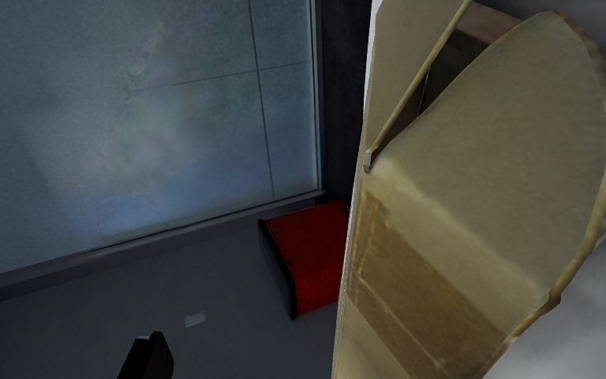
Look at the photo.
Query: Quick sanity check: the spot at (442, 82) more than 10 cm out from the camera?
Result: Yep
